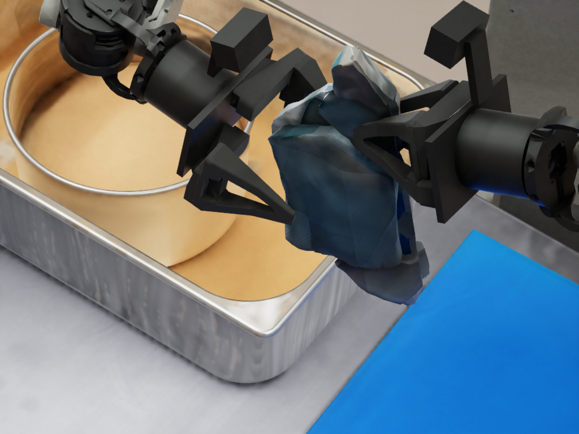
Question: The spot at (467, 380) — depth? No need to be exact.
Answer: The distance from the camera to the spot at (467, 380) is 6ft.

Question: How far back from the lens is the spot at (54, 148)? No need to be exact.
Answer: From where the picture was taken, the spot at (54, 148) is about 6ft away.

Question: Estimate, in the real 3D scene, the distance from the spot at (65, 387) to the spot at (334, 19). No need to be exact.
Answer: The direct distance between the spot at (65, 387) and the spot at (334, 19) works out to 5ft.

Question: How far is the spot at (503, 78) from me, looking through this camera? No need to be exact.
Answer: The distance between the lens and the spot at (503, 78) is 5ft.

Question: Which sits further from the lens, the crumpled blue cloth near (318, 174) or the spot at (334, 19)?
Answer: Between the spot at (334, 19) and the crumpled blue cloth near (318, 174), the more distant from the lens is the spot at (334, 19).

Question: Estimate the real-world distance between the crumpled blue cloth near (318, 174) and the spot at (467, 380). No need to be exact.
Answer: Measured point to point, the crumpled blue cloth near (318, 174) and the spot at (467, 380) are 1ft apart.

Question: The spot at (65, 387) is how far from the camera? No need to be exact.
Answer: From the lens, the spot at (65, 387) is about 6ft away.

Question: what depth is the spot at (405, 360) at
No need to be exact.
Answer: The z-distance from the camera to the spot at (405, 360) is 6ft.

